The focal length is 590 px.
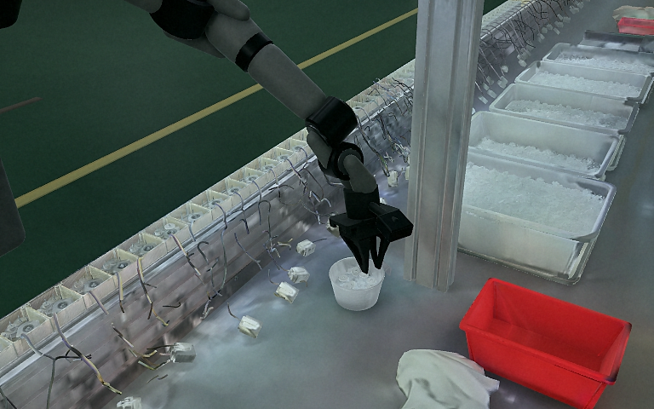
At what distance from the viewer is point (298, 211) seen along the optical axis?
1.146 metres

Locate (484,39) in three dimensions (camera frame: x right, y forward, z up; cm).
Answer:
(51.5, 192.1, 54.0)

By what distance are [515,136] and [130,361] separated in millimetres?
1026

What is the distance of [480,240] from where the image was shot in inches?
42.70

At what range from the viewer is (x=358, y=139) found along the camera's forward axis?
51.14 inches

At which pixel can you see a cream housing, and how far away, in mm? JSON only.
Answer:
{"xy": [67, 298], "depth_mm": 769}

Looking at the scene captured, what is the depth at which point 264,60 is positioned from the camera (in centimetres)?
87.3

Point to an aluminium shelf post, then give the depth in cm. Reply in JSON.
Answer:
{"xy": [439, 213], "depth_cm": 95.9}

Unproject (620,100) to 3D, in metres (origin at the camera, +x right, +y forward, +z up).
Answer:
(0.757, 1.512, 0.267)

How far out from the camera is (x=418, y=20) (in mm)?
823

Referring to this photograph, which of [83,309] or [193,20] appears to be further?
[193,20]

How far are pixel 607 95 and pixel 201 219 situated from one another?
1.159 meters

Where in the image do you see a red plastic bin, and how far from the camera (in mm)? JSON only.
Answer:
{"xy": [584, 357], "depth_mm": 873}

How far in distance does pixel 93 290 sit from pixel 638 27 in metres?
2.335

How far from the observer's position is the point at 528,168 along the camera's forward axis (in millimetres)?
1192

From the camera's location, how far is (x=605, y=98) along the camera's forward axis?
1.528m

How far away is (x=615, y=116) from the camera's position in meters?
1.527

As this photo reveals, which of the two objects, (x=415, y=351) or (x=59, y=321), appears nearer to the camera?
(x=59, y=321)

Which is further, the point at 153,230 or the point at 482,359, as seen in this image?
the point at 153,230

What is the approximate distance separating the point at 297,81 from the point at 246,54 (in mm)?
86
